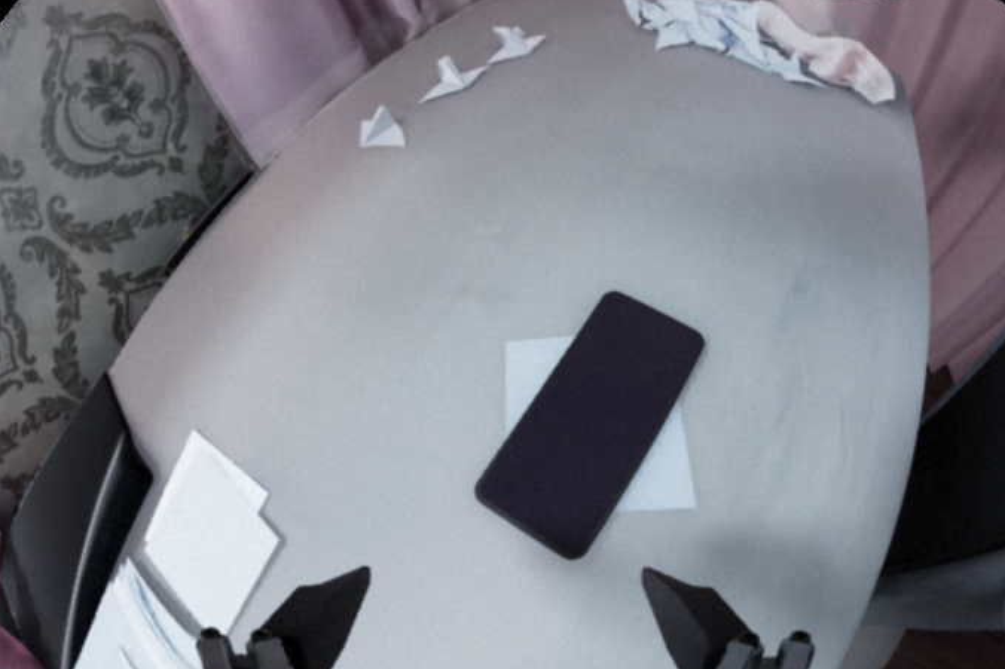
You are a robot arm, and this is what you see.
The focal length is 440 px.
Depth reading at the white paper seen at <680, 8>, in mm?
Answer: 357
46 mm of clearance, enough for the black phone seen at <610, 370>?
Answer: No
